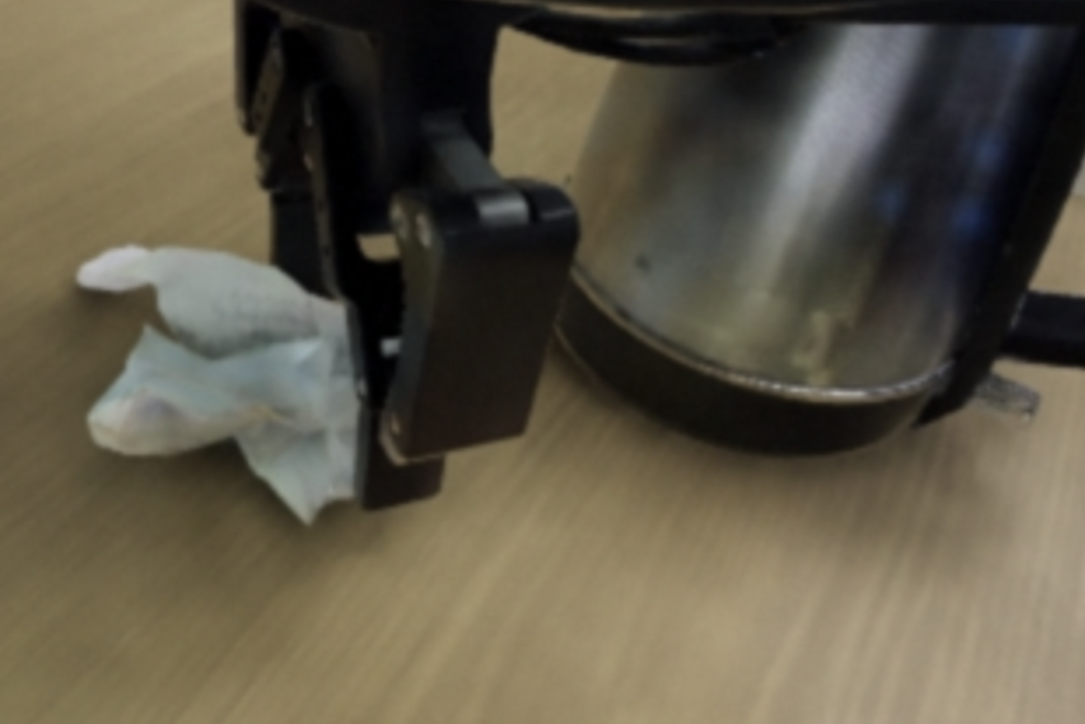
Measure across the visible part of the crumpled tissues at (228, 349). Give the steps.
Physical span ≈ 5.3 cm
Edge pixels: (191, 447), (260, 266)
Span in pixels = √((260 − 191)² + (447 − 266)²) = 194 px
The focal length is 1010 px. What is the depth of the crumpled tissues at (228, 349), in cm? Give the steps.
Distance = focal length × physical span / span in pixels = 1010 × 5.3 / 194 = 27.6 cm
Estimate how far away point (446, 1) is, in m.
0.17
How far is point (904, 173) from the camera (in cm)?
24.7
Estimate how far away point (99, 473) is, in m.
0.27
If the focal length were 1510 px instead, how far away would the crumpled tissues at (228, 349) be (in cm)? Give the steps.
Distance = focal length × physical span / span in pixels = 1510 × 5.3 / 194 = 41.3 cm
